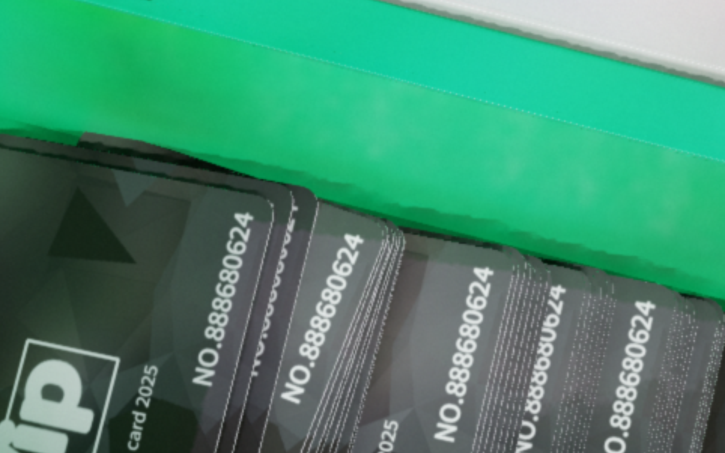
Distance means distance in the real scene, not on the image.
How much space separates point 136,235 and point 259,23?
0.222 ft

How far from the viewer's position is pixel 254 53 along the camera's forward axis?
0.292 metres

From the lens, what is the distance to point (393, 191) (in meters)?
0.348

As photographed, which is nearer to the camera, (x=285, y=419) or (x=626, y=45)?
(x=626, y=45)

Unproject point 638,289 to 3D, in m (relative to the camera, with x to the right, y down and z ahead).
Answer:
(0.043, 0.010, 0.347)

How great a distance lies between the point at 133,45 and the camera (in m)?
0.301

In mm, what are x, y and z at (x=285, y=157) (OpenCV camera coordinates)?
(-12, -11, 342)

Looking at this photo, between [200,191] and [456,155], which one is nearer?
[456,155]

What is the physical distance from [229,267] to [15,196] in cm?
3.8

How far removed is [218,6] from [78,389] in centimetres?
8.0

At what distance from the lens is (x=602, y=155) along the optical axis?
302 millimetres

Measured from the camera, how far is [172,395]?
0.338 metres

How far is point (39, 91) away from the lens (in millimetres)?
337

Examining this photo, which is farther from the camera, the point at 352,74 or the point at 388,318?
the point at 388,318

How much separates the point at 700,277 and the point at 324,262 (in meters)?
0.062

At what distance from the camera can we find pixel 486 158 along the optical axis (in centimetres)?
31.7

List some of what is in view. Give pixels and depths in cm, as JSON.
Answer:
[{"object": "black card", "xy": [51, 429], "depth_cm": 34.2}]

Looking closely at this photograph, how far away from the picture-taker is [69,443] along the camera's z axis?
1.117 ft
